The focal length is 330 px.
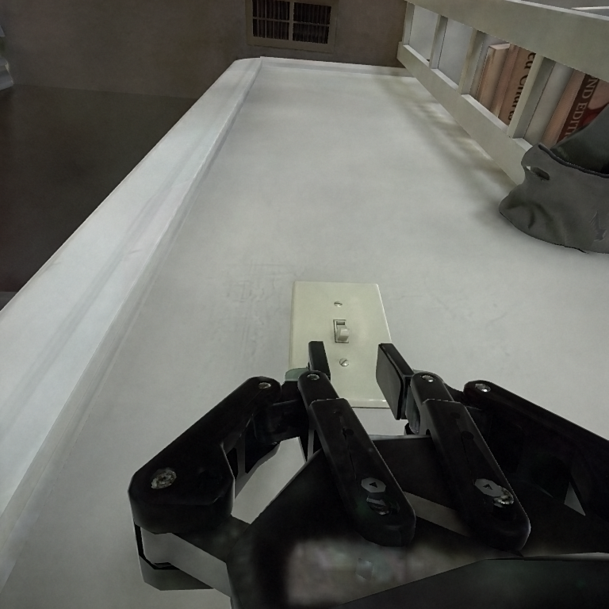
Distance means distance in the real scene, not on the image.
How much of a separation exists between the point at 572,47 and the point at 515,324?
34.6cm

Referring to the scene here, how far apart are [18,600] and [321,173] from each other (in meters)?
0.49

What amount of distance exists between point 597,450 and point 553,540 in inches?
1.58

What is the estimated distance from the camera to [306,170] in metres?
0.48

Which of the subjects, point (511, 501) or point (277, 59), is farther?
point (277, 59)

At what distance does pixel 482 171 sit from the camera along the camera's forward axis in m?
0.53

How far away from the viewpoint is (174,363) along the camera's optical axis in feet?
0.75

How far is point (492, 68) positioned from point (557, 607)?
787mm

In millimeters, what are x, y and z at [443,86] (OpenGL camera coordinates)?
(309, 483, -723)

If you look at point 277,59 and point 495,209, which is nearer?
point 495,209

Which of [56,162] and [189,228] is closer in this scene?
[189,228]

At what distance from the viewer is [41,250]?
1.62 meters

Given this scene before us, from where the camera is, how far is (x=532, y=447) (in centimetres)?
10.3

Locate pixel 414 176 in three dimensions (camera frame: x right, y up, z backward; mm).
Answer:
(167, 195, -496)

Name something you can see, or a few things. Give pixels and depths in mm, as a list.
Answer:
- book (490, 69): 594 mm

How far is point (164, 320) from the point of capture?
0.26 m

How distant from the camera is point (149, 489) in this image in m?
0.07

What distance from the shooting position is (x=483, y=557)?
6.1cm
